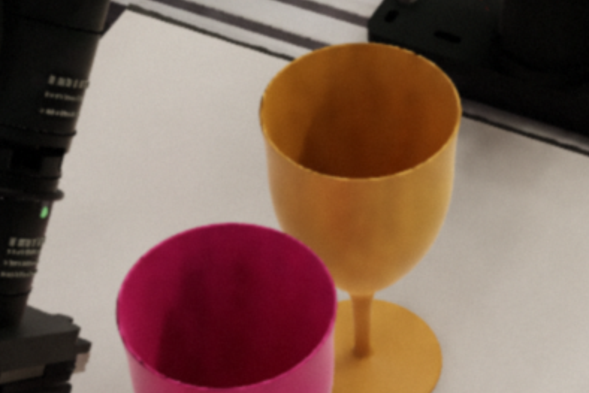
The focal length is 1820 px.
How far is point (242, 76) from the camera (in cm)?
101.3
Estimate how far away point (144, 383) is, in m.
0.676
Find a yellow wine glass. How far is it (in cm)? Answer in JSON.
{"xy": [361, 147], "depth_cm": 81.6}
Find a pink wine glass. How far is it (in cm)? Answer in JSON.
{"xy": [265, 354], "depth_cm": 75.2}
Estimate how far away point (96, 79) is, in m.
1.017
